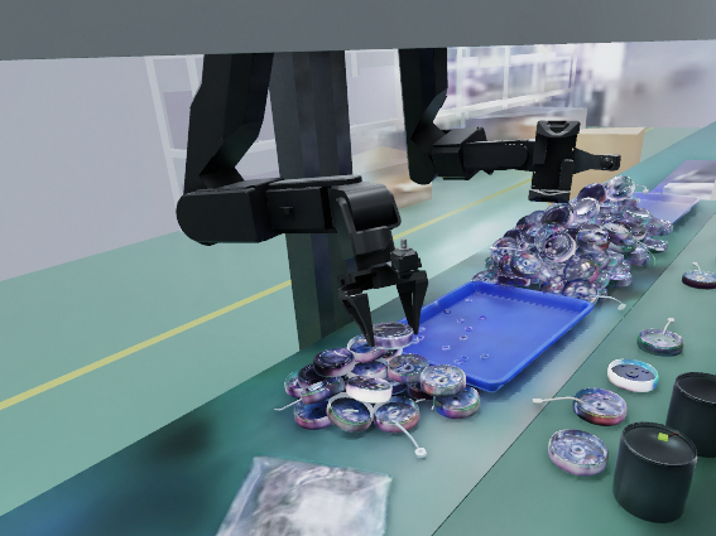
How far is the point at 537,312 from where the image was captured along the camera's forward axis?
3.135ft

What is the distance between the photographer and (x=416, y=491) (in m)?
0.561

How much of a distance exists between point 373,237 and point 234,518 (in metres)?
0.363

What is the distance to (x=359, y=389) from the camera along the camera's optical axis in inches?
26.89

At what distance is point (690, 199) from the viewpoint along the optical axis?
156.2 centimetres

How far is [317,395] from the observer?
0.677 metres

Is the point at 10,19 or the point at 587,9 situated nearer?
the point at 10,19

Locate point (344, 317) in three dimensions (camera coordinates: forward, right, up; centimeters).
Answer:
(113.9, -3.2, -11.2)

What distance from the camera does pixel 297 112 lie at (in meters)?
0.910

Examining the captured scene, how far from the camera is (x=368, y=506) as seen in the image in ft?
1.754

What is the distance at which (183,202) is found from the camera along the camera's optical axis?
2.679ft

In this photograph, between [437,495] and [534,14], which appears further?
[437,495]

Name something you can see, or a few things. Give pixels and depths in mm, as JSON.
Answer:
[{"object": "black cylindrical container", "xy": [653, 478], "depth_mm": 486}, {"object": "blue plastic tray", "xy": [517, 344], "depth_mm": 844}]

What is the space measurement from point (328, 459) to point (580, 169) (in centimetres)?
65.3

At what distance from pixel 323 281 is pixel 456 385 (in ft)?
1.379

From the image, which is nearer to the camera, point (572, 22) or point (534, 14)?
point (534, 14)

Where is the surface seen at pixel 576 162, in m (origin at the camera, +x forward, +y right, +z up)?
(0.903, 0.381, 0.183)

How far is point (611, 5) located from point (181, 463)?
2.479 feet
